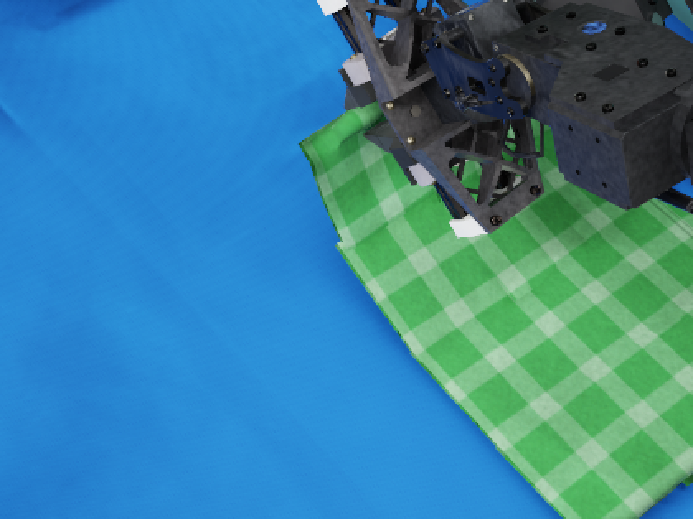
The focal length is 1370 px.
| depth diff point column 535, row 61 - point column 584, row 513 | -20 centimetres |
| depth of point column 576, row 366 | 83 centimetres |
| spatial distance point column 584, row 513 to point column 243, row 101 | 37 centimetres |
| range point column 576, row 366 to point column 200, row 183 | 28 centimetres |
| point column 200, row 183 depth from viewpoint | 91 centimetres |
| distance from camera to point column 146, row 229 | 89 centimetres |
